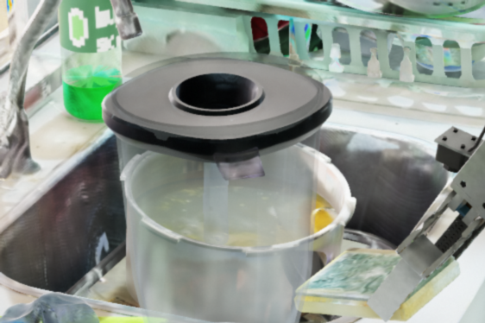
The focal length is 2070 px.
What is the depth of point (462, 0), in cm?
210.7
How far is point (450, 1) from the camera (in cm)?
210.0
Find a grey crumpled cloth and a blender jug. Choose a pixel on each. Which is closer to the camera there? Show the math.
Grey crumpled cloth: pixel (32, 315), depth ~ 169.0 cm
Blender jug: pixel (236, 212), depth ~ 145.7 cm
Depths: 145.7 < 169.0
Closer: blender jug
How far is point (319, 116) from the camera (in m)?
1.469
